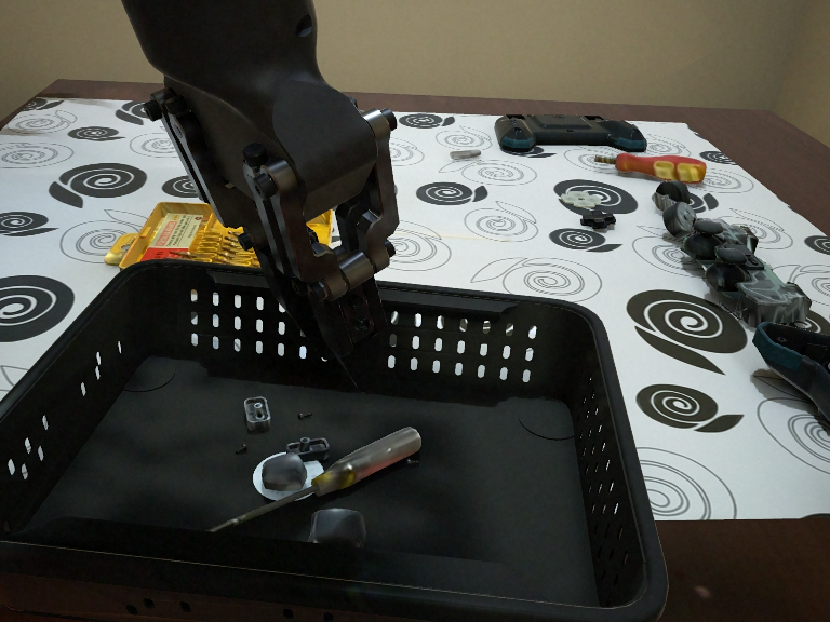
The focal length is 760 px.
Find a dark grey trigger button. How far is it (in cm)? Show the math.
Position in the image: (290, 468)
Edges: (261, 471), (306, 471)
Apparent size = 306 - 261 = 45 px
Actual size ≈ 1.9 cm
Depth = focal length × actual size / apparent size = 760 × 1.9 / 45 = 32.1 cm
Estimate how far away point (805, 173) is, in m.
0.749
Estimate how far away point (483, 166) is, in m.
0.706
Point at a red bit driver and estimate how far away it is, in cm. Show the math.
Position in the image: (679, 165)
Edges: (595, 156), (705, 173)
Apparent size = √((705 - 595)² + (173 - 156)²) = 111 px
Actual size ≈ 9.9 cm
Depth = focal length × actual size / apparent size = 760 × 9.9 / 111 = 67.8 cm
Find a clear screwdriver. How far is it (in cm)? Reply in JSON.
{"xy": [389, 450], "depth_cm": 33.8}
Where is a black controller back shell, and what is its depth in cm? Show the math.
Position in the image: (559, 126)
Edges: (495, 132), (642, 134)
Apparent size = √((642 - 495)² + (134 - 132)²) = 147 px
Actual size ≈ 15.0 cm
Depth = focal length × actual size / apparent size = 760 × 15.0 / 147 = 77.6 cm
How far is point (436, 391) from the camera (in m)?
0.394
